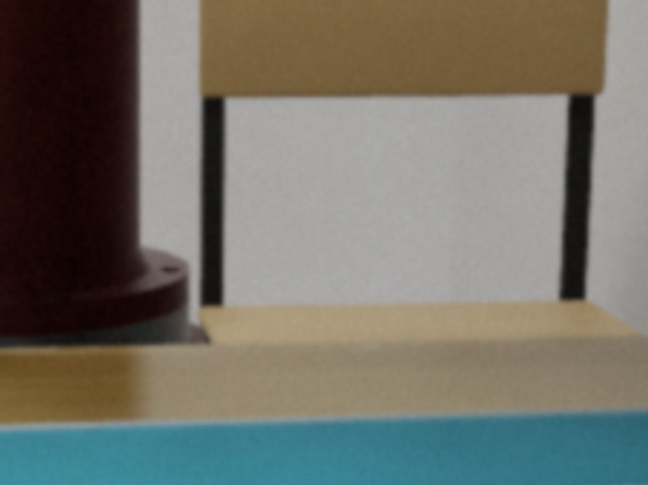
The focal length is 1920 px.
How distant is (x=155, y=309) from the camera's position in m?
0.617

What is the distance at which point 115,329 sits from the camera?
604 millimetres

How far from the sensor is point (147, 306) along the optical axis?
0.613 metres

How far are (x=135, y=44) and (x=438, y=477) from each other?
0.327m

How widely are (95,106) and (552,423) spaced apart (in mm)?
277

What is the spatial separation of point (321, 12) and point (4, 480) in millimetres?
1616

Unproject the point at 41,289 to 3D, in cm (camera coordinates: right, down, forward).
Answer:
(-8.9, 1.5, 60.1)

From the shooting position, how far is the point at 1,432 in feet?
1.158

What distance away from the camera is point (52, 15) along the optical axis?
0.593m

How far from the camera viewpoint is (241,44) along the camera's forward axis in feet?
6.253

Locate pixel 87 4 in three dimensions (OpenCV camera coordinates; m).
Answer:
(-0.074, -0.075, 0.601)

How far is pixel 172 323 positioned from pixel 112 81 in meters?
0.082

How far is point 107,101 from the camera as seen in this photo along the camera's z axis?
0.613m

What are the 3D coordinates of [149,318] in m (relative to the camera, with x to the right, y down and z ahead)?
(-0.056, 0.024, 0.615)

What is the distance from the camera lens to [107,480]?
324 mm

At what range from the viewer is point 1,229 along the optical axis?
1.959 ft
